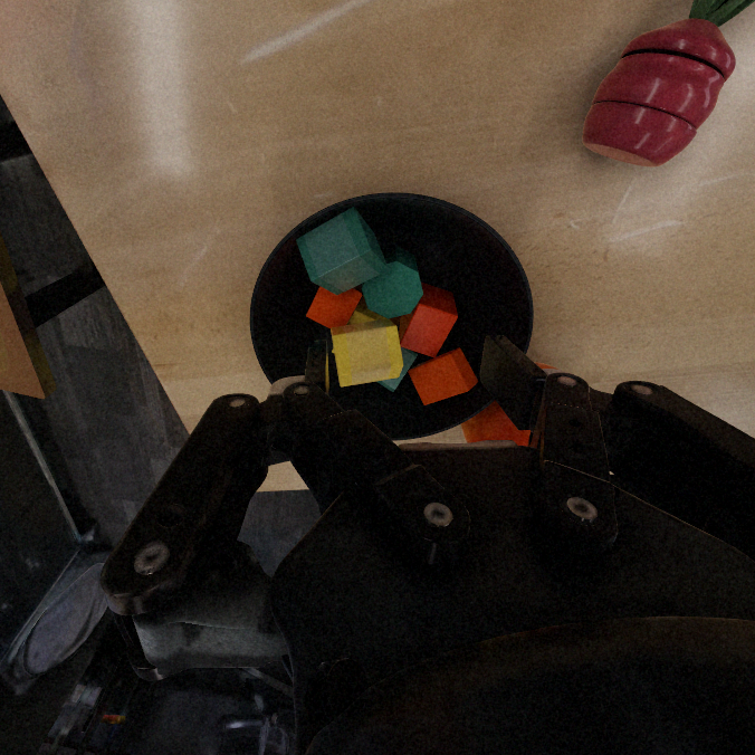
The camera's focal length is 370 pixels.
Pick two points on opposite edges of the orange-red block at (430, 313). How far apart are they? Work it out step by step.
Physical size ≈ 5.0 cm
Opposite edges: (411, 349), (444, 290)
Size in pixels = √((444 − 411)² + (349 − 290)²) = 68 px
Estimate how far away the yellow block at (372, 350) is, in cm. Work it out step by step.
Physical size ≈ 4.1 cm
Opposite edges: (335, 357), (400, 346)
Size in pixels = √((400 − 335)² + (357 − 346)²) = 66 px
Distance = focal length × physical size ÷ size in pixels = 370 × 4.1 ÷ 66 = 23.0 cm
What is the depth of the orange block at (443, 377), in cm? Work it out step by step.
Physical size ≈ 4.0 cm
Opposite edges: (416, 389), (470, 366)
Size in pixels = √((470 − 416)² + (389 − 366)²) = 59 px
Distance = focal length × physical size ÷ size in pixels = 370 × 4.0 ÷ 59 = 25.1 cm
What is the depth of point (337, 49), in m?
0.20
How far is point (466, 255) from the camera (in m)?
0.24
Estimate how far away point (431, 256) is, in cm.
25.6
